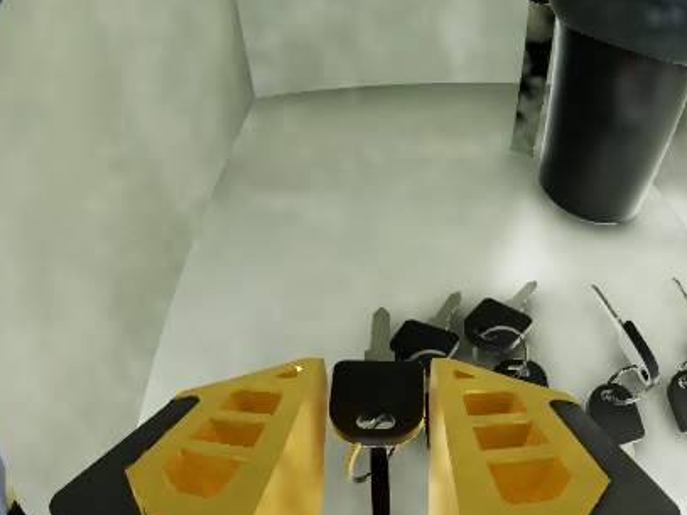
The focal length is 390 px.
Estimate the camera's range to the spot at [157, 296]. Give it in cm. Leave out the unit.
16.3

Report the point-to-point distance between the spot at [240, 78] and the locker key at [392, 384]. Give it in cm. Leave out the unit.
27.9

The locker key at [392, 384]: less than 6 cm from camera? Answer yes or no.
no

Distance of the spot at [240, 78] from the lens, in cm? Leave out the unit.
28.7

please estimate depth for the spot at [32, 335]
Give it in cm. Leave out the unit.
8.7

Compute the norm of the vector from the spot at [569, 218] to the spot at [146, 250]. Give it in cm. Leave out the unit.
20.9

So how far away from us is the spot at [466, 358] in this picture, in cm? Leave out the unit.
14.2

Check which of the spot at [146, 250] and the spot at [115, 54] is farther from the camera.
spot at [146, 250]

